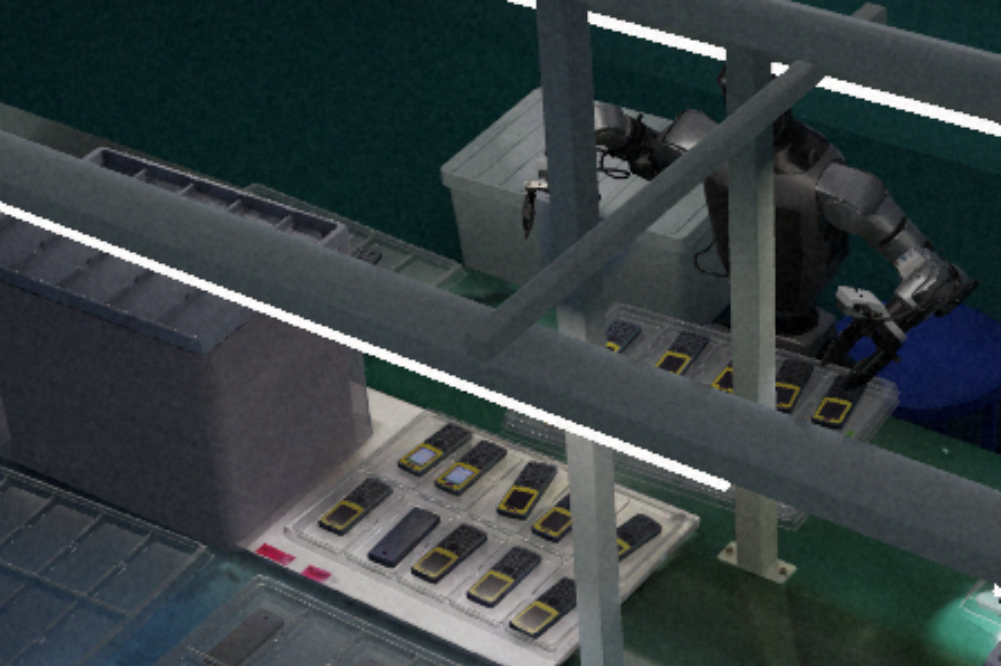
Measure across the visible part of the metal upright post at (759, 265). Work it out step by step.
Real span ≈ 5.6 cm
Opposite edges: (731, 265), (775, 265)
Apparent span = 775 - 731 = 44 px
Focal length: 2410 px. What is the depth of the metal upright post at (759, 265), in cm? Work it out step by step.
Depth = focal length × real span / apparent span = 2410 × 5.6 / 44 = 306.7 cm
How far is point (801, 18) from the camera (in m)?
2.309
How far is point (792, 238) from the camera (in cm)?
357.4
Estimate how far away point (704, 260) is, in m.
4.971
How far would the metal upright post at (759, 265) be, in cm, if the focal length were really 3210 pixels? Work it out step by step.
Depth = focal length × real span / apparent span = 3210 × 5.6 / 44 = 408.5 cm
